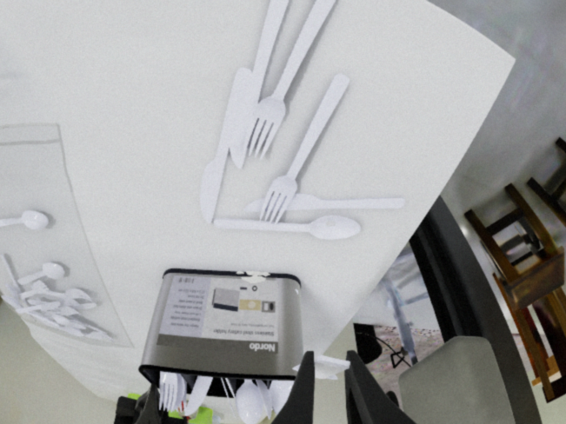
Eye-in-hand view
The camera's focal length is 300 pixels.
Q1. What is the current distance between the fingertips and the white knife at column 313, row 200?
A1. 186 mm.

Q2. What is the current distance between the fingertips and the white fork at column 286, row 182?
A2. 179 mm.

